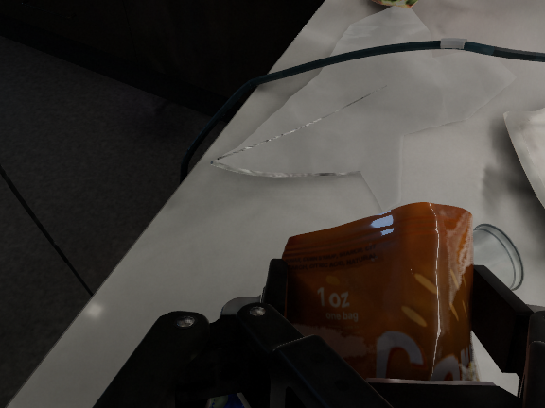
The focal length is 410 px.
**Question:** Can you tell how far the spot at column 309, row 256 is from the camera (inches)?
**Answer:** 5.6

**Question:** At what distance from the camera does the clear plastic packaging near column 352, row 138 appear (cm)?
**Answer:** 34.9

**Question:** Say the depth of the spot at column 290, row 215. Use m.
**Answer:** 0.310

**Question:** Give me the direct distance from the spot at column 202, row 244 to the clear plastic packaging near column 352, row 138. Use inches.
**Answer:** 6.1

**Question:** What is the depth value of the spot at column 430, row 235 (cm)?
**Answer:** 11.0

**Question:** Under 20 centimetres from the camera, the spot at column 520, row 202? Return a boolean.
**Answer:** False

